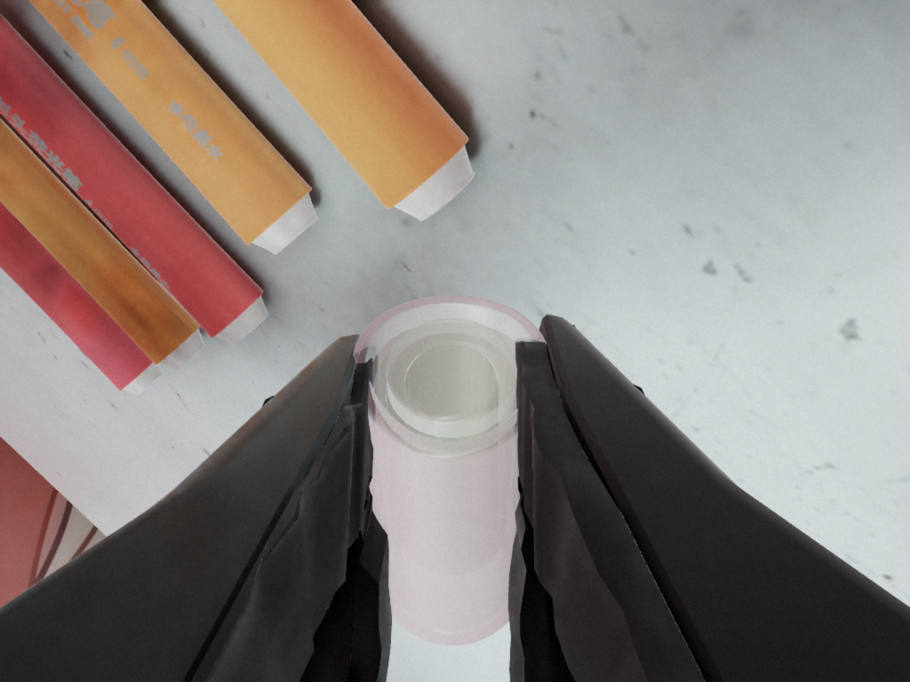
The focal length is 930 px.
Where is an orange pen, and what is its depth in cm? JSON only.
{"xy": [162, 74], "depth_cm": 16.3}
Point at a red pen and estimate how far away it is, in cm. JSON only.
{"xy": [35, 103], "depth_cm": 20.0}
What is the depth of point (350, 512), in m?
0.06
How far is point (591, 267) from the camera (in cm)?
14.7
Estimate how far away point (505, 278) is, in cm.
16.2
